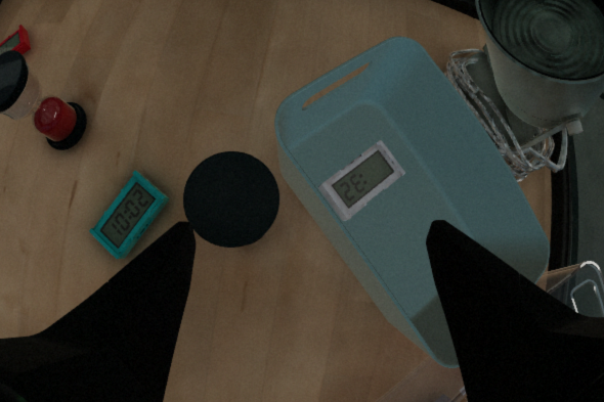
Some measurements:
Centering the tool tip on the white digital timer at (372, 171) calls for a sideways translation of 0.059 metres right.
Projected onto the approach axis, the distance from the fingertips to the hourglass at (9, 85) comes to 0.084 metres.
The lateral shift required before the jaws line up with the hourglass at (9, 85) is 0.187 metres left.
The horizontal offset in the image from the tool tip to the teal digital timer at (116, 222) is 0.140 metres left.
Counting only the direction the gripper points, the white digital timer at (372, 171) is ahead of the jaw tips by 0.138 metres.
